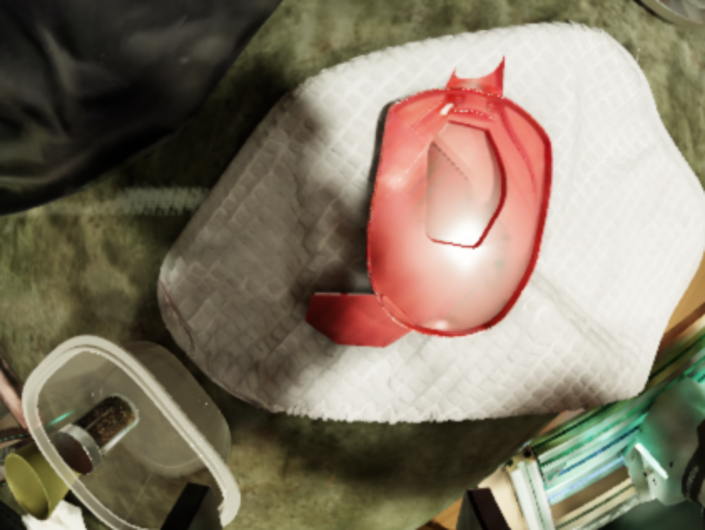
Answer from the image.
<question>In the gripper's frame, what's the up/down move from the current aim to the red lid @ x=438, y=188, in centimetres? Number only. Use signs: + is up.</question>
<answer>+9.0</answer>
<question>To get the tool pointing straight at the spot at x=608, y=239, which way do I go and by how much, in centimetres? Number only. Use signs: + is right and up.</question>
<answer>+21.9, +5.1</answer>
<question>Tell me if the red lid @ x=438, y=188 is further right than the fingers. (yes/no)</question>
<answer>yes</answer>
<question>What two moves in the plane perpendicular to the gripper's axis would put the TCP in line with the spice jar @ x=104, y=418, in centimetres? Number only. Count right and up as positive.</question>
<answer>-21.3, -10.1</answer>
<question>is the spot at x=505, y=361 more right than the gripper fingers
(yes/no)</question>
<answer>yes</answer>
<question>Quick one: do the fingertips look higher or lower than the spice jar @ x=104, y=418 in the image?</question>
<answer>lower</answer>
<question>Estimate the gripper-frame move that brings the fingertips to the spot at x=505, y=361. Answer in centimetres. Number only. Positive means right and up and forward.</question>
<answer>+11.7, -3.8, +17.1</answer>
